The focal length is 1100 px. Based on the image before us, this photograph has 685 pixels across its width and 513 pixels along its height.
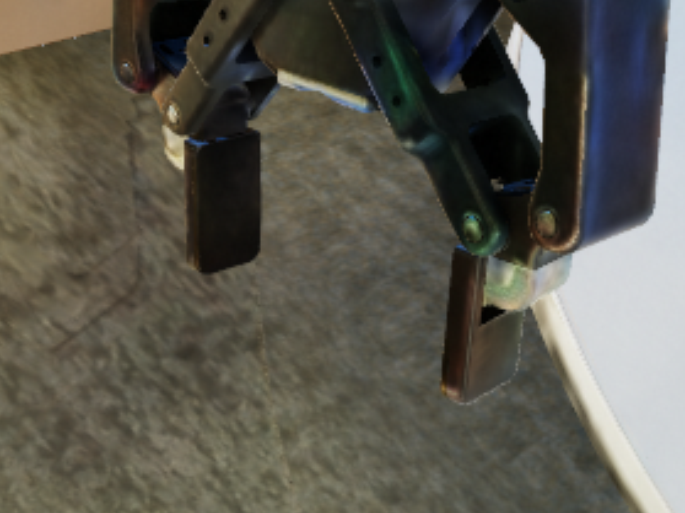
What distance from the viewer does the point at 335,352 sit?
60.30 inches

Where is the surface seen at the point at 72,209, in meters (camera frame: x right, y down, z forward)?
(-0.381, -0.063, 1.609)

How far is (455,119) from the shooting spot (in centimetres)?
22.5

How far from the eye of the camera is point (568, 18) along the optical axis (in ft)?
0.643

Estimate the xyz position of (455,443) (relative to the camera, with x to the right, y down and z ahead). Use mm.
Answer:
(154, 253, 1466)

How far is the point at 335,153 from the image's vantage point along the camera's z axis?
1832 millimetres

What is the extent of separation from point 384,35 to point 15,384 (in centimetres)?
124.4

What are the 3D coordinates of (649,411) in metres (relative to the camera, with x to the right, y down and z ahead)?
(0.175, 0.088, 0.610)

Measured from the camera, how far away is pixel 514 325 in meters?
0.249

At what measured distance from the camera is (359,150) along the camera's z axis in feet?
6.073

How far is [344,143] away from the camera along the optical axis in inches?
73.05

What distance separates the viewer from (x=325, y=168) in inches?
70.88

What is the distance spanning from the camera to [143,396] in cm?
140.9
